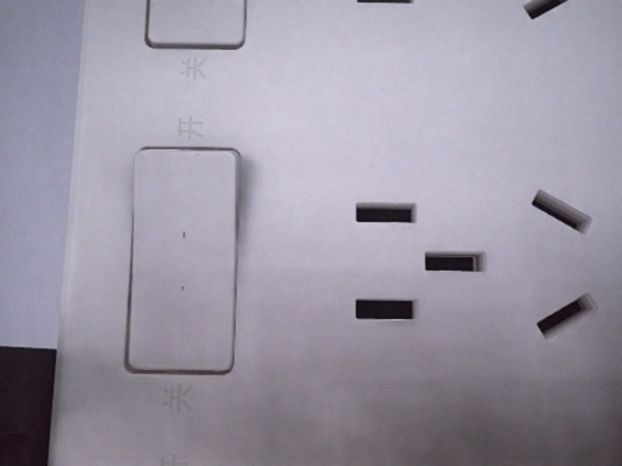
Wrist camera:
the spot at pixel (x=448, y=345) camera range (mm): 72
distance from camera to the spot at pixel (x=519, y=7) (mm): 79
the spot at pixel (x=448, y=345) to the spot at pixel (x=158, y=157) straight line (mm): 45
camera depth of the spot at pixel (x=382, y=166) (mm): 76
the spot at pixel (x=384, y=464)–the spot at pixel (x=348, y=314) distance (mm): 19
the spot at pixel (x=158, y=157) range from camera (mm): 72
